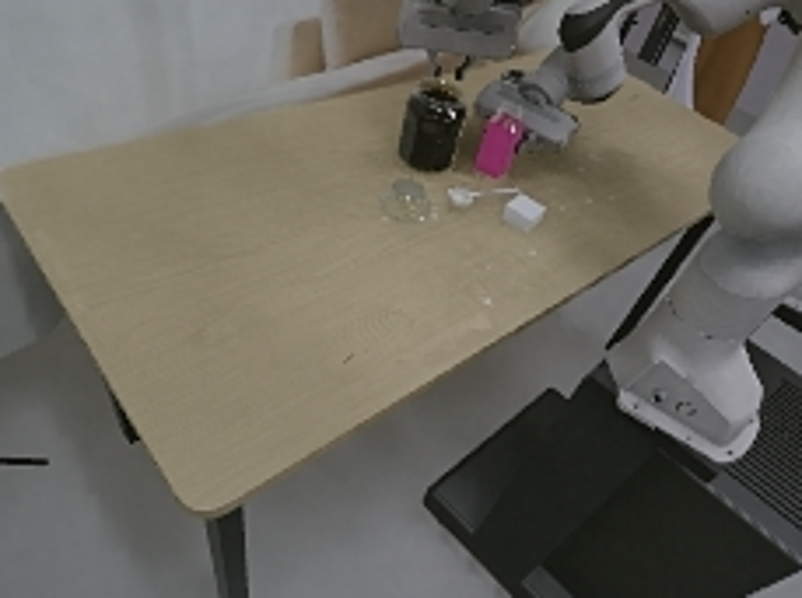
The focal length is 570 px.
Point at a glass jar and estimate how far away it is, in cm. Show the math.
Position in the image: (425, 134)
Opposite edges: (420, 174), (443, 81)
Apparent size = √((443 − 420)² + (174 − 81)²) = 96 px
True size ≈ 17.4 cm
Distance from the camera = focal length × true size / apparent size = 570 × 17.4 / 96 = 103.3 cm
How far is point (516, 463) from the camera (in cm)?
144.8
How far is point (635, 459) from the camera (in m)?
0.844
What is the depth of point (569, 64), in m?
1.111
